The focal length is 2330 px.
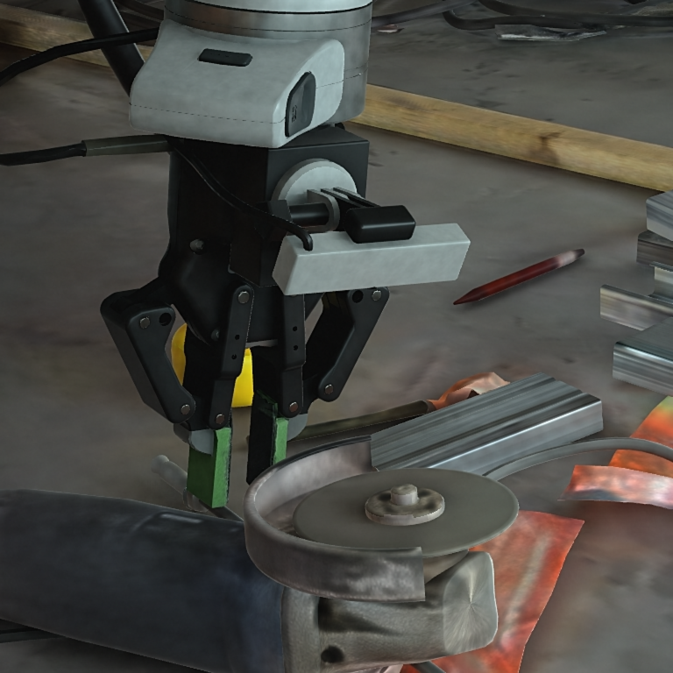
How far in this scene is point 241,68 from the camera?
0.933m

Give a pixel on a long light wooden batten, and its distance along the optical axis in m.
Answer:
[499, 137], 1.534 m

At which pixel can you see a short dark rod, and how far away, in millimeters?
[379, 416], 1167 millimeters

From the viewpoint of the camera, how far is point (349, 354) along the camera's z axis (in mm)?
1053

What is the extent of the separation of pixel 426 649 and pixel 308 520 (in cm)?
6.5

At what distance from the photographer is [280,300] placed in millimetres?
1021

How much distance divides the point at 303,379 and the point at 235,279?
0.221ft

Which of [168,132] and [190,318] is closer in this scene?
[168,132]

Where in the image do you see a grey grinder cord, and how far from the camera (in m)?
[539, 456], 1.070 m

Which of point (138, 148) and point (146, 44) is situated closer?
point (138, 148)

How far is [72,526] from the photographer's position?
960mm

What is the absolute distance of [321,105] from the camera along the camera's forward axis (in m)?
0.958

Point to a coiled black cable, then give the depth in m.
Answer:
(550, 18), 1.795 m

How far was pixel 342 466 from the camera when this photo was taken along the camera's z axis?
36.82 inches

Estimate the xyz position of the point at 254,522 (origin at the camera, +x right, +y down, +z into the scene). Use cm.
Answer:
(-3.0, 6.9, 85.9)

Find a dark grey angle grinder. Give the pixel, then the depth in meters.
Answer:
[371,553], 0.824 meters

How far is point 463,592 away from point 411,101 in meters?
0.770

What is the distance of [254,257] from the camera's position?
3.184ft

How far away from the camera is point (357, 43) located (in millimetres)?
974

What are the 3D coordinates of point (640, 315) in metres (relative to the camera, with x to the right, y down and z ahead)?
(0.157, -0.011, 1.206)

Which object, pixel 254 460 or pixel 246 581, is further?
pixel 254 460

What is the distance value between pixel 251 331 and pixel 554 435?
18.4 centimetres
